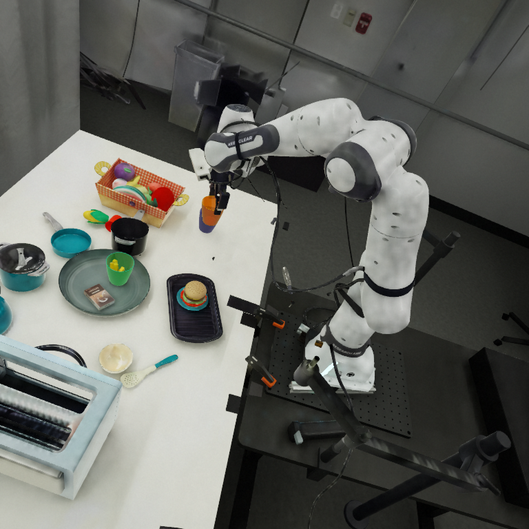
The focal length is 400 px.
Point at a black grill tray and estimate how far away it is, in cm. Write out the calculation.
Position in the image: (200, 329)
Endpoints: (168, 310), (218, 306)
Size in pixels = √((218 − 168)² + (310 − 306)²) = 50 px
Real size ≈ 15.3 cm
Depth = focal length × real size ÷ size in pixels = 400 × 15.3 ÷ 50 = 122.4 cm
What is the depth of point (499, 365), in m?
1.361
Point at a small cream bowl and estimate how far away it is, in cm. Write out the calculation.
Position in the image: (120, 360)
Endpoints: (98, 358), (132, 358)
Size in pixels = 132 − 98 = 34 px
Real size ≈ 8.2 cm
Depth = focal length × real size ÷ size in pixels = 400 × 8.2 ÷ 34 = 96.5 cm
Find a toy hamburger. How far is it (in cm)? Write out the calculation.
Position in the image: (191, 295)
Endpoints: (193, 281), (193, 307)
Size in pixels = 307 − 281 = 26 px
Real size ≈ 7.9 cm
Depth = focal length × real size ÷ size in pixels = 400 × 7.9 ÷ 26 = 121.5 cm
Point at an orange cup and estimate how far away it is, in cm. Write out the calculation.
Position in the image: (207, 216)
Endpoints: (212, 195), (212, 225)
Size in pixels = 225 − 195 = 30 px
Real size ≈ 10.1 cm
Depth = focal length × real size ÷ size in pixels = 400 × 10.1 ÷ 30 = 134.7 cm
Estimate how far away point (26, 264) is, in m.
1.044
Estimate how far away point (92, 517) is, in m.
0.799
